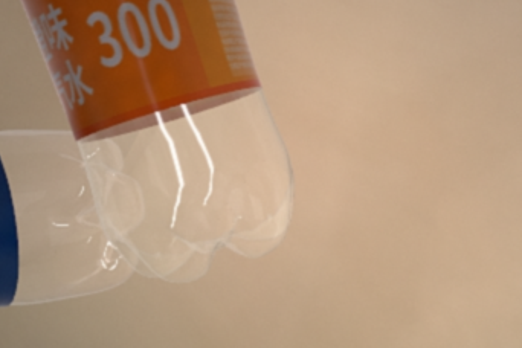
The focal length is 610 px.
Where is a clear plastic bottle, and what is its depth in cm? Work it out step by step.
Pixel: (151, 46)
Endpoints: (58, 93), (245, 37)
Size in pixels = √((245 - 58)² + (93 - 37)²) = 195 px
Physical size ≈ 5.4 cm
Distance from the camera = focal length · physical size / size in pixels = 610 · 5.4 / 195 = 16.9 cm
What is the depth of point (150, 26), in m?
0.155
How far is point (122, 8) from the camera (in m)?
0.152
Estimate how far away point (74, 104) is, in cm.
16.5
